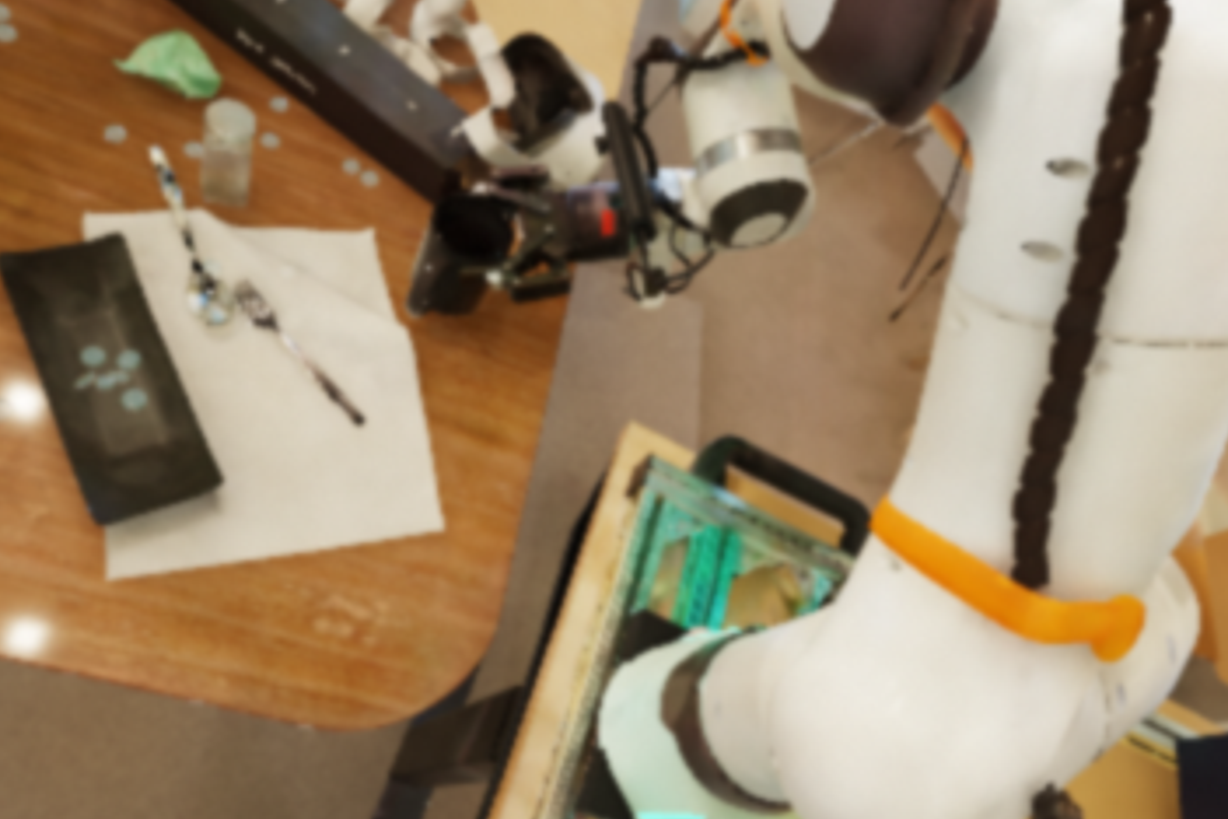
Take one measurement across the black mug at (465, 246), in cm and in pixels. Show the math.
Actual size ≈ 12.0 cm
Edge pixels: (443, 314), (482, 198)
Apparent size = √((482 − 443)² + (314 − 198)²) = 122 px
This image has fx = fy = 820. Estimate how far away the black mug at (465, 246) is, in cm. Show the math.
Depth = focal length × actual size / apparent size = 820 × 12.0 / 122 = 80.7 cm
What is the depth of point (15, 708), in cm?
124.1
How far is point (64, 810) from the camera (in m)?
1.215
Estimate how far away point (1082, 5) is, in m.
0.283
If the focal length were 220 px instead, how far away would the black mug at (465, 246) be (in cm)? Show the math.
Depth = focal length × actual size / apparent size = 220 × 12.0 / 122 = 21.6 cm
